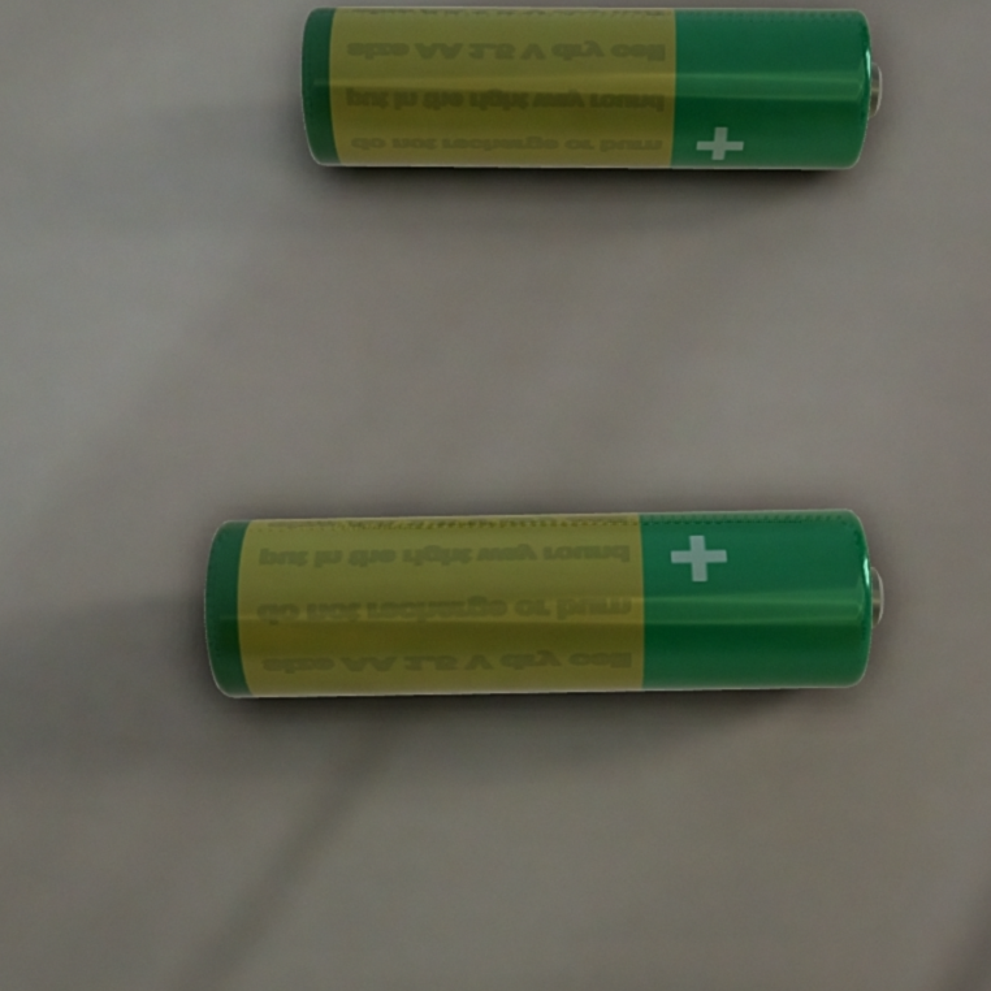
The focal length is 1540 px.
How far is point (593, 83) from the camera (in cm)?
13.0
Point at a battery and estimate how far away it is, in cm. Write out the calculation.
Pixel: (739, 579)
Endpoints: (204, 609), (882, 597)
Apparent size = sqrt((882 - 204)^2 + (609 - 597)^2) = 678 px
True size ≈ 4.9 cm
Distance = focal length * true size / apparent size = 1540 * 4.9 / 678 = 11.1 cm
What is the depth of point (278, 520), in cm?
11.6
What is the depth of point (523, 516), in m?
0.116
